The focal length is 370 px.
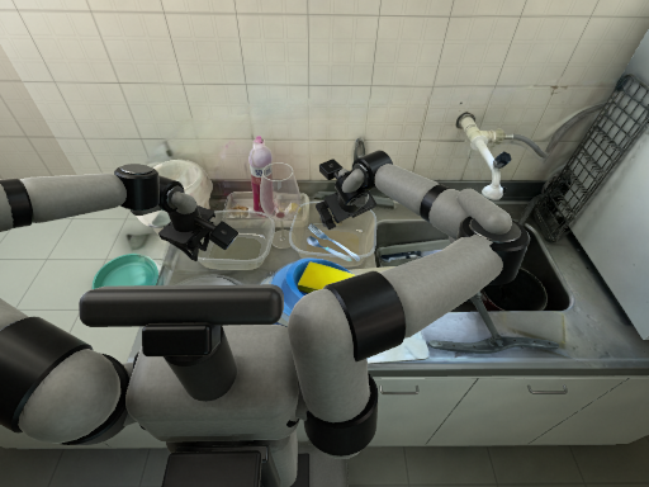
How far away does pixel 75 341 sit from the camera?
1.176 ft

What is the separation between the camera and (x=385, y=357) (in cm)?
83.3

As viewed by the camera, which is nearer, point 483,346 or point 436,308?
point 436,308

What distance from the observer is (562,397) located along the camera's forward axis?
1.11m

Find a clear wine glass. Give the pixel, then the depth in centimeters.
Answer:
(275,187), 89.3 centimeters

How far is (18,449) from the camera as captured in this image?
5.005ft

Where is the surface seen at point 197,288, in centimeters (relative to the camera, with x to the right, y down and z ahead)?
(-11.5, 4.1, 33.7)

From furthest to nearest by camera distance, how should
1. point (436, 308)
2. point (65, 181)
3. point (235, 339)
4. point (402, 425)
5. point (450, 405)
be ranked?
point (402, 425), point (450, 405), point (65, 181), point (235, 339), point (436, 308)

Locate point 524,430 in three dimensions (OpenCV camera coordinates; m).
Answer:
(0.726, 0.680, 1.357)

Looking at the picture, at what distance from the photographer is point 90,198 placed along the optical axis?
533 millimetres

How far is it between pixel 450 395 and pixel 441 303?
31.93 inches

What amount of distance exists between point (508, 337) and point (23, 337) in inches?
35.11

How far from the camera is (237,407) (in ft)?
1.35

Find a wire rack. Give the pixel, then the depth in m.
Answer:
(616, 146), 0.895 m

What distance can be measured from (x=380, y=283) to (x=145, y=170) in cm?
42.6

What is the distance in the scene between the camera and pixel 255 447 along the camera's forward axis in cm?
48.0

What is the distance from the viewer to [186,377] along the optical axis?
0.36 metres

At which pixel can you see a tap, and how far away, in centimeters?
[482, 136], 92.5 centimeters

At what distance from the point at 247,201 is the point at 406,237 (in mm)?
519

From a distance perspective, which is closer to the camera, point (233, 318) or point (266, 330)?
point (233, 318)
